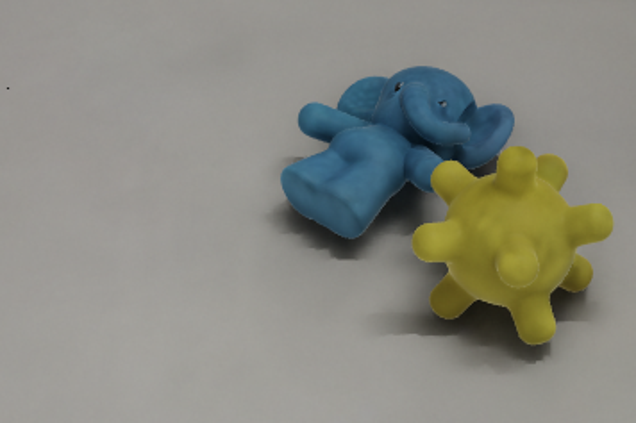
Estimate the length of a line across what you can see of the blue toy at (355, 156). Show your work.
Real size ≈ 8.9 cm
Opposite edges: (285, 197), (470, 91)
Size in the image = √((470 − 285)² + (197 − 91)²) = 213 px
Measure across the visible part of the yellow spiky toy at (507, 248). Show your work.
Real size ≈ 5.6 cm
Opposite edges: (491, 303), (535, 157)
Size in the image = √((535 − 491)² + (303 − 157)²) = 152 px
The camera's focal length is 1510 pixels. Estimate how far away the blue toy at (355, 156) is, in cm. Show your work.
Depth = focal length × real size / size in the image = 1510 × 8.9 / 213 = 63.1 cm
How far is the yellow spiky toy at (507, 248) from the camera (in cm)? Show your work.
Depth = focal length × real size / size in the image = 1510 × 5.6 / 152 = 55.6 cm
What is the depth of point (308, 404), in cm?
55.5
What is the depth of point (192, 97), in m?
0.689
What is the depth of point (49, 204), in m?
0.649
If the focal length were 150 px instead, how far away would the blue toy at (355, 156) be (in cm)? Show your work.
Depth = focal length × real size / size in the image = 150 × 8.9 / 213 = 6.3 cm
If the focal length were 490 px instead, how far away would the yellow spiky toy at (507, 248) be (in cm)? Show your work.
Depth = focal length × real size / size in the image = 490 × 5.6 / 152 = 18.1 cm
